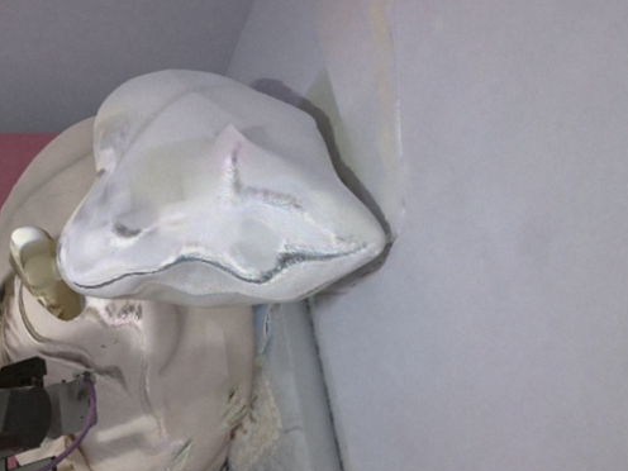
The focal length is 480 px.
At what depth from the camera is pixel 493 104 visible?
1.665 ft

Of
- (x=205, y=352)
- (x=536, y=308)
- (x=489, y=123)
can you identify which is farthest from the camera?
(x=205, y=352)

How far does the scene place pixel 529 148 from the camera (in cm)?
46.9

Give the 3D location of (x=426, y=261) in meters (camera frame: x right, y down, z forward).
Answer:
(0.136, 0.031, 0.594)

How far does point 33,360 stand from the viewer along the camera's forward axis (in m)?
0.566

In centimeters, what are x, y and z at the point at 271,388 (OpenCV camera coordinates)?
(-7.2, 25.5, 79.8)

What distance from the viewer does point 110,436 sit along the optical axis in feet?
2.209

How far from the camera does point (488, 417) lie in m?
0.509

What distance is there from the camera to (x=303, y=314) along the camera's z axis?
0.841m

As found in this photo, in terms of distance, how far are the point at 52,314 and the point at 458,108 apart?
581 mm

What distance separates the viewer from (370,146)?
2.296ft

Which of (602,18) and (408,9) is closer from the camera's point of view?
(602,18)

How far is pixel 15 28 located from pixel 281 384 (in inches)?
36.28

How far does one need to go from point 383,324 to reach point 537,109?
0.337 metres

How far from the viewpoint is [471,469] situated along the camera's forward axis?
20.78 inches

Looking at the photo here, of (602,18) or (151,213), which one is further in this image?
(151,213)

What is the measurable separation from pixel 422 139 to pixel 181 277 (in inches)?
13.79

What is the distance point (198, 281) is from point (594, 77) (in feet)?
1.546

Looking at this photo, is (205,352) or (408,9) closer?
(408,9)

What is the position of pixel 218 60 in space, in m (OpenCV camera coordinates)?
(-0.255, -0.466, 1.253)

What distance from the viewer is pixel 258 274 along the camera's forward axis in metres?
0.603

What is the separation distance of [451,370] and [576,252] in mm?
201

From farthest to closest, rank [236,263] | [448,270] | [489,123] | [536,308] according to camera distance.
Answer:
[236,263]
[448,270]
[489,123]
[536,308]
